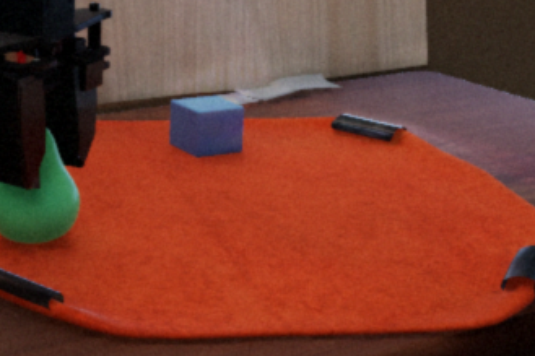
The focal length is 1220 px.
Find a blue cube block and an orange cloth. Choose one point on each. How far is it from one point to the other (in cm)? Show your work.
Blue cube block: at (197, 127), depth: about 65.9 cm
Orange cloth: at (178, 217), depth: about 57.3 cm
Difference across the image: about 4.5 cm
Depth difference = 65.9 - 57.3 = 8.6 cm
Distance = sqrt(difference across the image^2 + depth difference^2) = sqrt(4.5^2 + 8.6^2) = 9.7 cm
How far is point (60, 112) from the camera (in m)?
0.532
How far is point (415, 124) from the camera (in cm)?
74.9
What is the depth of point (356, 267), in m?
0.518
